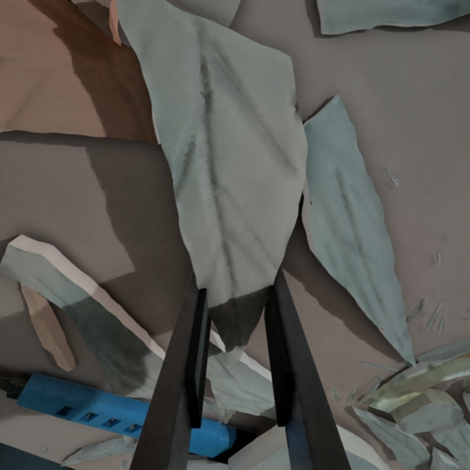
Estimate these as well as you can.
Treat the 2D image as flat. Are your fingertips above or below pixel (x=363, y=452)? The fingertips appear above pixel (x=363, y=452) in the 2D image.
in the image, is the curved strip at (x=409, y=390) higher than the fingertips No.
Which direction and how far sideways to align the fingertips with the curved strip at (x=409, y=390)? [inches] Just about 4.3 in right.
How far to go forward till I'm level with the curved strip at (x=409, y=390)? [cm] I'd say 0.6 cm.
